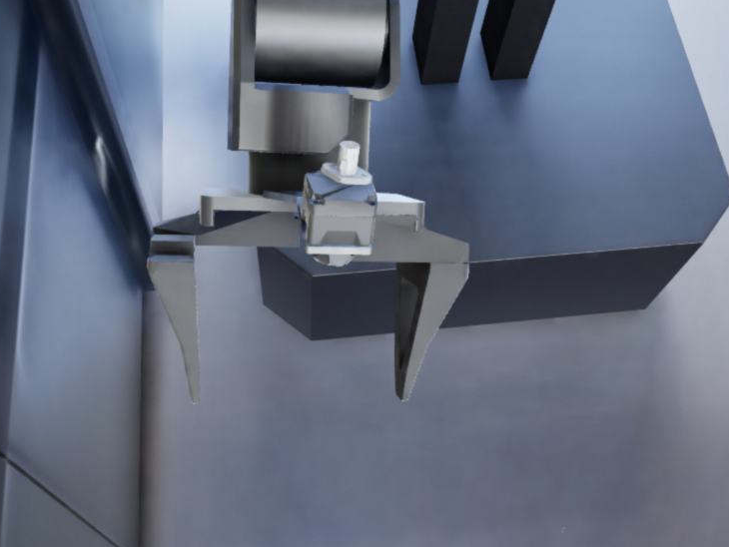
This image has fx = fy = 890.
Q1. Pixel (x=283, y=179) is how far from the camera? [inches]
A1. The z-distance from the camera to pixel (x=283, y=179) is 15.7 inches.

Q2. Pixel (x=633, y=117) is how far from the camera? [inches]
A2. The z-distance from the camera to pixel (x=633, y=117) is 45.8 inches.

Q3. Pixel (x=284, y=69) is how far from the camera? [inches]
A3. The z-distance from the camera to pixel (x=284, y=69) is 15.7 inches.

Q4. Pixel (x=106, y=249) is how far from the camera? [inches]
A4. The z-distance from the camera to pixel (x=106, y=249) is 40.2 inches.

Q5. Pixel (x=633, y=134) is how far from the camera? [inches]
A5. The z-distance from the camera to pixel (x=633, y=134) is 45.3 inches.

Q6. Pixel (x=555, y=81) is how far from the camera? [inches]
A6. The z-distance from the camera to pixel (x=555, y=81) is 46.5 inches.

